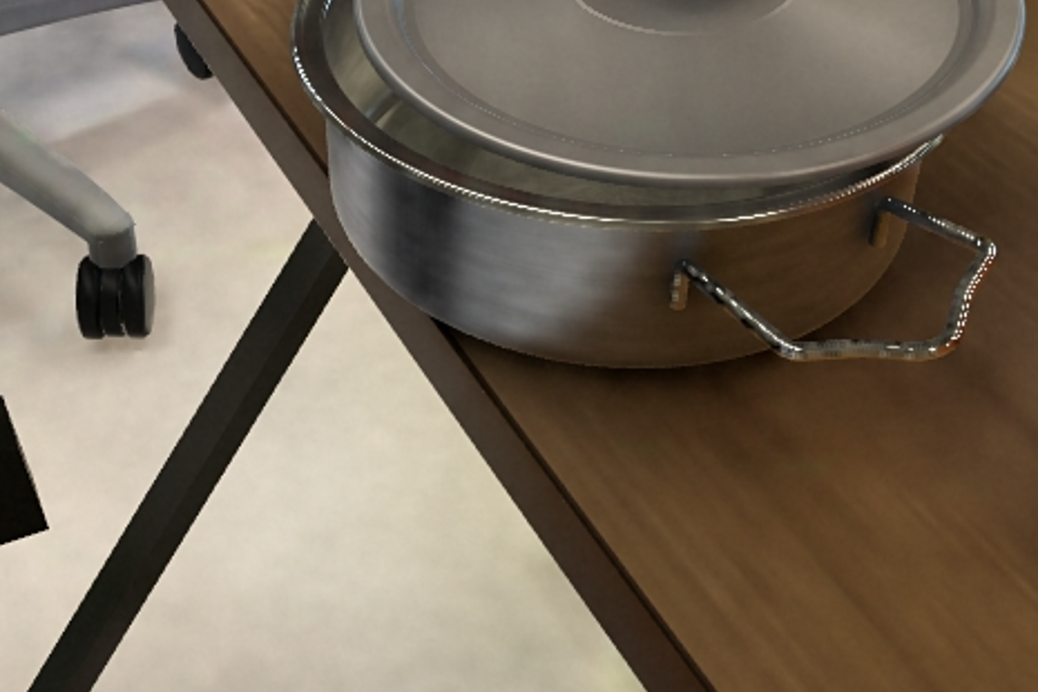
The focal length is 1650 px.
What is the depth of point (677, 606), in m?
0.195
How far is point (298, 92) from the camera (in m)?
0.287
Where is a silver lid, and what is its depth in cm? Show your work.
Position in the image: (760, 12)
Endpoints: (352, 11), (1026, 11)
Apparent span = 1026 - 352 = 674 px
True span ≈ 9.7 cm
Distance = focal length · true span / apparent span = 1650 · 9.7 / 674 = 23.7 cm
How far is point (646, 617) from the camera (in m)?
0.196
